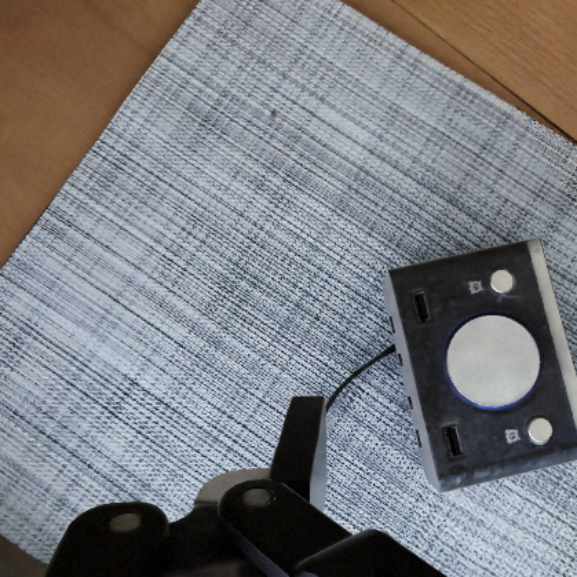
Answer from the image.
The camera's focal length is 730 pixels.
lateral/vertical alignment correction for the surface at (347, 190)
1. 0.05 m left and 0.02 m up 2. 0.05 m right and 0.02 m up
1. 0.05 m left and 0.02 m up
lateral/vertical alignment correction for the surface at (87, 114)
1. 0.19 m right and 0.06 m down 2. 0.19 m right and 0.06 m up 3. 0.19 m left and 0.06 m up 4. 0.19 m left and 0.06 m down
3. 0.19 m left and 0.06 m up
In the approach direction, what's the distance between the fingertips and the small black box?
1. 0.21 m 2. 0.13 m
2. 0.13 m
